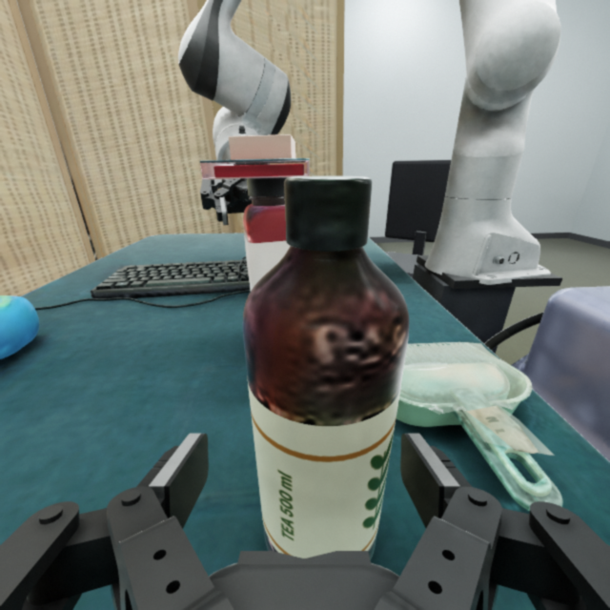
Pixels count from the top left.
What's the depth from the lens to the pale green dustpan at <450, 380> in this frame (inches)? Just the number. 10.1
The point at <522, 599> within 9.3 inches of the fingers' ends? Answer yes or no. Yes
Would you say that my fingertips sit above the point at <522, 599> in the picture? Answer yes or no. Yes
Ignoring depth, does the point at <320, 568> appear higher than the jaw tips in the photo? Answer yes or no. No
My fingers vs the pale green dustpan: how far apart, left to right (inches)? right by 4.9
